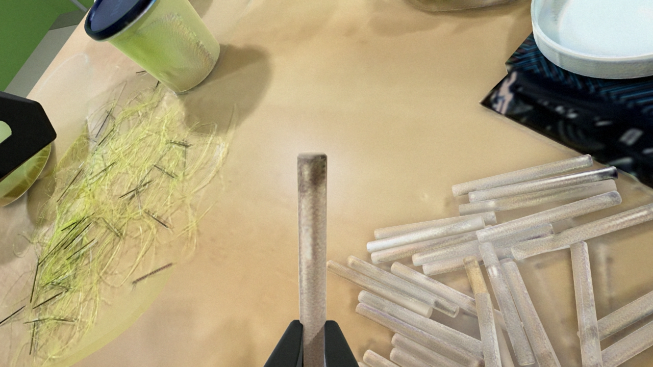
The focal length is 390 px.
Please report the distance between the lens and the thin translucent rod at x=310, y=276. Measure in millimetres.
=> 93 millimetres
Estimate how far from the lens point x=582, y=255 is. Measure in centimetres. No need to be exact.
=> 18 centimetres
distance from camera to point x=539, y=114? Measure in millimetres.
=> 225 millimetres
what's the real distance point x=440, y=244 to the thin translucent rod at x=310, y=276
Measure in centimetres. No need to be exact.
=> 14 centimetres
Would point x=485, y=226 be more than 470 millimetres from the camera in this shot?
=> No
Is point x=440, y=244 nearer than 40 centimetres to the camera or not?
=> Yes
